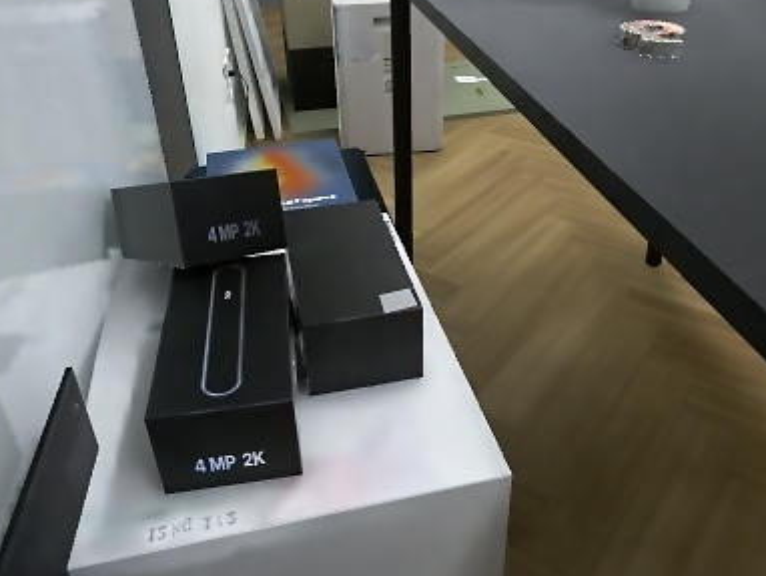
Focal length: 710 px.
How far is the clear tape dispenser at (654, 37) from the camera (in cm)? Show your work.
Physical size ≈ 7.3 cm
Opposite edges: (617, 34), (683, 41)
Size in pixels = √((683 − 617)² + (41 − 34)²) = 66 px
Distance from the camera = focal length × physical size ÷ size in pixels = 710 × 7.3 ÷ 66 = 78.5 cm
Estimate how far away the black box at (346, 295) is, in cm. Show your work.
Physical size ≈ 10.4 cm
Opposite edges: (293, 304), (412, 284)
Size in pixels = √((412 − 293)² + (304 − 284)²) = 121 px
Distance from the camera = focal length × physical size ÷ size in pixels = 710 × 10.4 ÷ 121 = 61.0 cm
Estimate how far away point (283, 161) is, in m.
1.085
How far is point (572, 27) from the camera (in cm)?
84.1
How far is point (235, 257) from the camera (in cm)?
63.9
